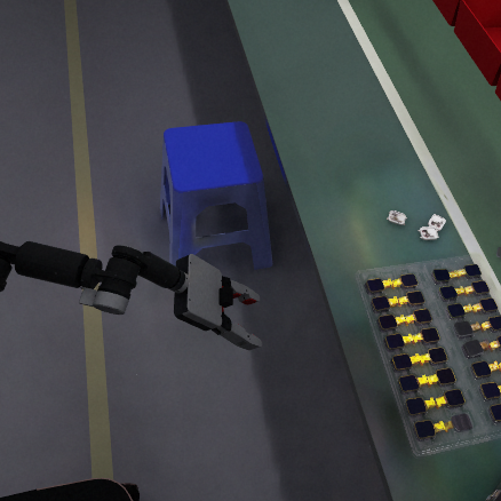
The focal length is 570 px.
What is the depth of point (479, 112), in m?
1.83
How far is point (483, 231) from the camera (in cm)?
153.0
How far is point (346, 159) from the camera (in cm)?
162.1
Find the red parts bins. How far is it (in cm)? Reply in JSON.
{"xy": [485, 23], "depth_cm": 125.5}
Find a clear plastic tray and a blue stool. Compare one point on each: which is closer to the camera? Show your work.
Clear plastic tray: pixel (467, 420), depth ≈ 119.8 cm
Blue stool: pixel (187, 181), depth ≈ 186.4 cm
Depths: 119.8 < 186.4
Closer: clear plastic tray
